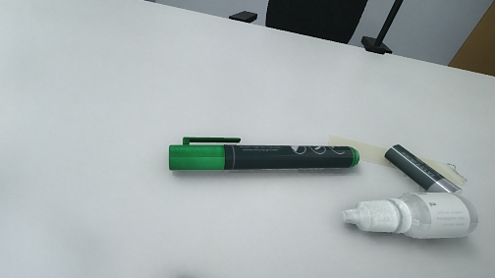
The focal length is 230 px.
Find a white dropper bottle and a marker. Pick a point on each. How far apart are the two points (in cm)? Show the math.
White dropper bottle: at (452, 210), depth ≈ 11.4 cm
Marker: at (236, 157), depth ≈ 13.8 cm
Offset across the image ≈ 10.8 cm
Depth offset = 13.8 - 11.4 = 2.4 cm
Distance = √(offset across the image² + depth offset²) = √(10.8² + 2.4²) = 11.1 cm
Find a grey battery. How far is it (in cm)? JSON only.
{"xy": [438, 184], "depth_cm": 15.1}
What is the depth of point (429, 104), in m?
0.302
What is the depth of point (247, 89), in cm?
25.5
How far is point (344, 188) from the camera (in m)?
0.151
